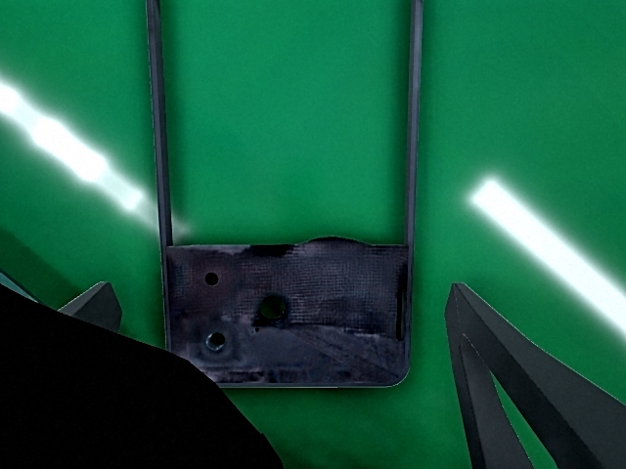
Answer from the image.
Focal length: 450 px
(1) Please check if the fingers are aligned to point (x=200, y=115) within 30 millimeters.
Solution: No.
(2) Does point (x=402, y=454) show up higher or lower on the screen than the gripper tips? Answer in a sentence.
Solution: In the picture, point (x=402, y=454) appears lower than the gripper tips.
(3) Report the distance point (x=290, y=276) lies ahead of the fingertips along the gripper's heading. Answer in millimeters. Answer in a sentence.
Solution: Along the tool axis, point (x=290, y=276) sits beyond the tool tip by 7 millimeters.
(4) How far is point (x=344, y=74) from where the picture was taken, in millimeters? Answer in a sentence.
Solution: From the lens, point (x=344, y=74) is about 135 millimeters away.
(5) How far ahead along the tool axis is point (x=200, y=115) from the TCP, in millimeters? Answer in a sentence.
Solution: Moving straight along its axis, the tool tip reaches the level of point (x=200, y=115) after 38 millimeters.
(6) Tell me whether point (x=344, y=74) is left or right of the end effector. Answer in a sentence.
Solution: Point (x=344, y=74) lies to the gripper's right.
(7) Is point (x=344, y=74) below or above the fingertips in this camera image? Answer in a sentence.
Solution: Point (x=344, y=74) appears above the fingertips in the camera image.
